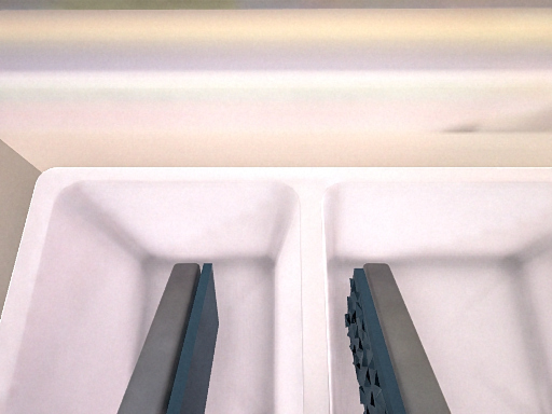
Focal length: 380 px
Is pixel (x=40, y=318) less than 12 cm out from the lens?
Yes
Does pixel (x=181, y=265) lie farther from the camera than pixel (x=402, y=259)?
No
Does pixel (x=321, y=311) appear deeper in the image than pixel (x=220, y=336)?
No
